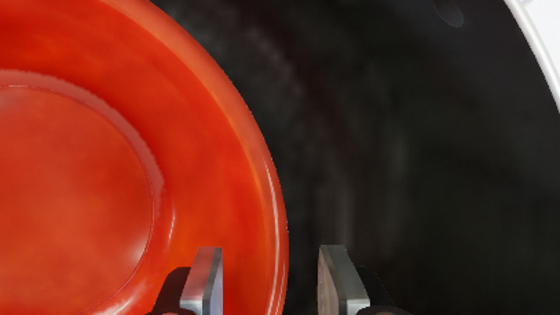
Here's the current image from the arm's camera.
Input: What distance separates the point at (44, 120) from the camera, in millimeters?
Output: Roughly 170 millimeters.
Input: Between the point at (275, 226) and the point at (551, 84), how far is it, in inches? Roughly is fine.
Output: Best guess: 3 inches.
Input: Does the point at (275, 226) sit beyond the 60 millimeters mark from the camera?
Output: yes
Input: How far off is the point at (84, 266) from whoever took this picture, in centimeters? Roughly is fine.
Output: Somewhere near 18 centimeters.
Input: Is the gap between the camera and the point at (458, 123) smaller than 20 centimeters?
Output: yes
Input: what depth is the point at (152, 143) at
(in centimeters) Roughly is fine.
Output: Looks like 18 centimeters.
